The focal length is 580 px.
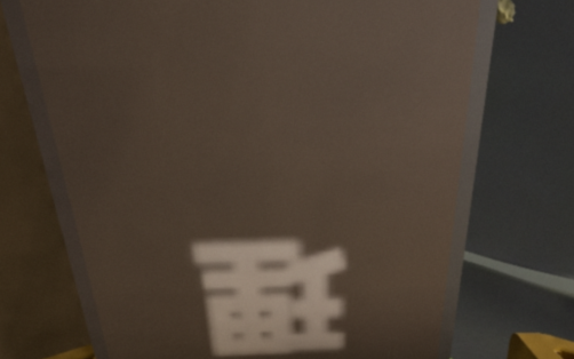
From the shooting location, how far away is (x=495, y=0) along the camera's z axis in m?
0.050

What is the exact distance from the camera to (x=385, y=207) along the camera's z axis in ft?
0.199

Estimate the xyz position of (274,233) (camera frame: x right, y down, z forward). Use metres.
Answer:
(-0.001, 0.006, 0.062)

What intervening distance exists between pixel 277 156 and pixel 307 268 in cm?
1.4

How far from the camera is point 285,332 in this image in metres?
0.069

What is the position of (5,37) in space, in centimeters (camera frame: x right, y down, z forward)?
(-7.0, -3.6, 15.0)

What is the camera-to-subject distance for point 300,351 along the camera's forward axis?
0.071 metres

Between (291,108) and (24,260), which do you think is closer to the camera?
(291,108)

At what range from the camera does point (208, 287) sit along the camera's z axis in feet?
0.216

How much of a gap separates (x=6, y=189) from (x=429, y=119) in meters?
0.138

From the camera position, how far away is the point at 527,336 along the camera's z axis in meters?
0.090

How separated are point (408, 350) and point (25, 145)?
12.9 cm

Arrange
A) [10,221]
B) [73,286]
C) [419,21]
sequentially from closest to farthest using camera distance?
[419,21] < [10,221] < [73,286]

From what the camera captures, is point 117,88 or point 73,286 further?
point 73,286

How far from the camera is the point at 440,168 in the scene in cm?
5.8

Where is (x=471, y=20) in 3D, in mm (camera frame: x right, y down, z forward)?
(17, -14, 51)

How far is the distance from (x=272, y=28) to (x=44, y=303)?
15.6cm

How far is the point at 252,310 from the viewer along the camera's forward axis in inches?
2.65

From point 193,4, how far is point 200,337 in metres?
0.039

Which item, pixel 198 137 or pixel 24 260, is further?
pixel 24 260

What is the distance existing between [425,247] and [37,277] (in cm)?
14.5

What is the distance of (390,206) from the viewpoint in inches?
2.39

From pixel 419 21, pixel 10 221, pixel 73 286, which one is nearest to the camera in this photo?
pixel 419 21
